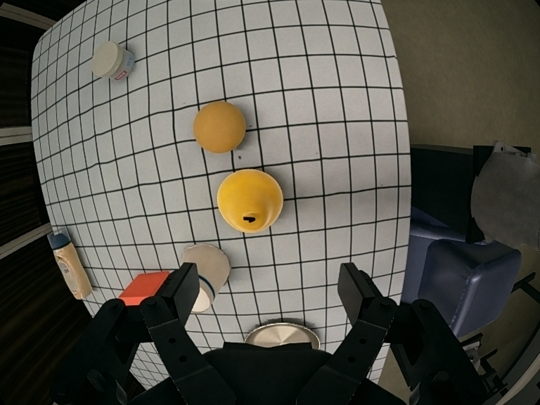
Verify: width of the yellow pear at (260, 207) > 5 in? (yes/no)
no
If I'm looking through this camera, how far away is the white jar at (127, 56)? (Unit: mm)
233 mm
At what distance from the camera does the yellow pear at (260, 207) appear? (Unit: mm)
218 mm
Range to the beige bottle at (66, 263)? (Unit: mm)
299 mm
